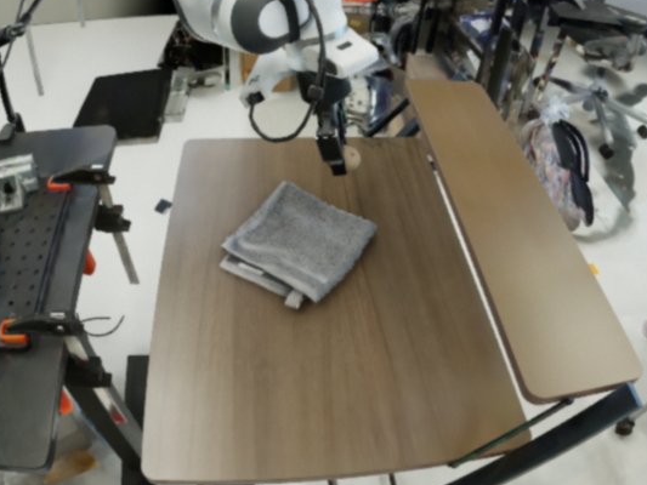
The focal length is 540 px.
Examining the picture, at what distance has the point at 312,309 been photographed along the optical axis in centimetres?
70.9

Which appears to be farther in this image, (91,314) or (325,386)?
(91,314)

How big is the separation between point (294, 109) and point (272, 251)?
1.672 metres

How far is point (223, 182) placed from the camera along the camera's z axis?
88.2 cm

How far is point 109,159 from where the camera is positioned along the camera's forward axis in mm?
819

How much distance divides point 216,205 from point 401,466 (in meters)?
0.488

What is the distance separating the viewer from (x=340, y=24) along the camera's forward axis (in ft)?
2.085

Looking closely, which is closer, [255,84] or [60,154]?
[255,84]

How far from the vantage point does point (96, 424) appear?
934mm

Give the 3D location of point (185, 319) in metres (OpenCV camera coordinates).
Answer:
(-0.182, 0.103, 0.686)

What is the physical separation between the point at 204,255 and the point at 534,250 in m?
0.455

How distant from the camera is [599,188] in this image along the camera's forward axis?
2.050 metres

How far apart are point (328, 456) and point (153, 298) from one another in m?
1.136

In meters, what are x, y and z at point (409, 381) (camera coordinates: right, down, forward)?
(0.102, 0.171, 0.636)

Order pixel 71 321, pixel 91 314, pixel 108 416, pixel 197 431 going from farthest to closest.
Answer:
pixel 91 314
pixel 108 416
pixel 197 431
pixel 71 321

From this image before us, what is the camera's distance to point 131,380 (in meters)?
1.290

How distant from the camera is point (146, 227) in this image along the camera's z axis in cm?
177.8
